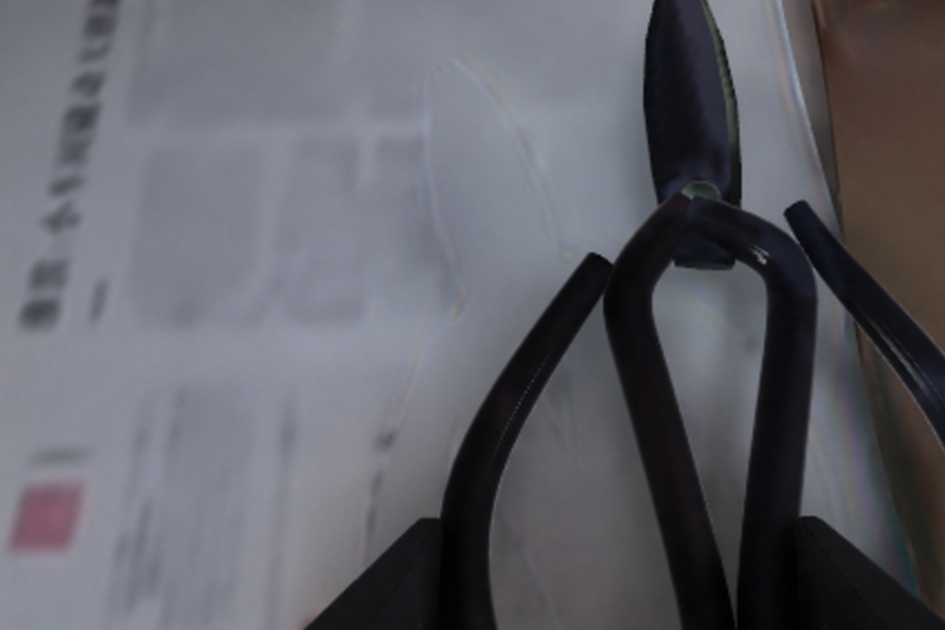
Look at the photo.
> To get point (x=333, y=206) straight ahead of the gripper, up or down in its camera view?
up
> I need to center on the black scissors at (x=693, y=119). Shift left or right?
right
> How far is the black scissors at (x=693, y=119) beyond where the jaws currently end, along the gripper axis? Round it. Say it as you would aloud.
six centimetres
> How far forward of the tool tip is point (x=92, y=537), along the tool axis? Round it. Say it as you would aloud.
three centimetres
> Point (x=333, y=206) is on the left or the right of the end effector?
left
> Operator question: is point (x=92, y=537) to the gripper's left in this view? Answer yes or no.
yes
